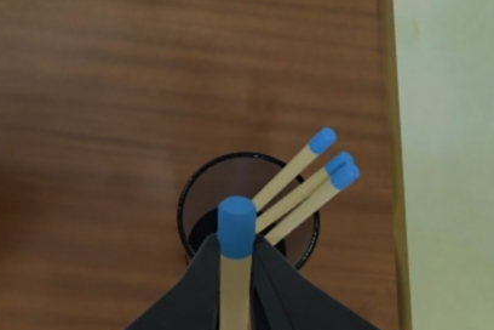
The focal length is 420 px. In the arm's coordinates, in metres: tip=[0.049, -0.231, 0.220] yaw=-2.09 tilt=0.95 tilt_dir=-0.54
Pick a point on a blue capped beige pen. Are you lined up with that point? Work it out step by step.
Blue capped beige pen: at (308, 155)
Where the gripper would land if lowered straight down: (210, 323)
Offset right in the picture ≈ 0.053 m
Offset up in the picture ≈ 0.084 m
Picture right, in the arm's axes = (cos(yaw), sin(yaw)) = (cos(-2.09), sin(-2.09)) = (-0.496, -0.868)
Picture up, in the arm's axes = (-sin(yaw), cos(yaw)) = (0.868, -0.496)
Move = offset right × picture right + offset up × picture up = 0.053 × (-0.496, -0.868) + 0.084 × (0.868, -0.496) = (0.047, -0.088) m
Goal = tip + move = (0.049, -0.231) + (0.047, -0.088) = (0.096, -0.319) m
Length of the move = √(0.047² + (-0.088)²) = 0.100 m
Lined up (within 0.02 m)? 0.100 ≥ 0.02, so no
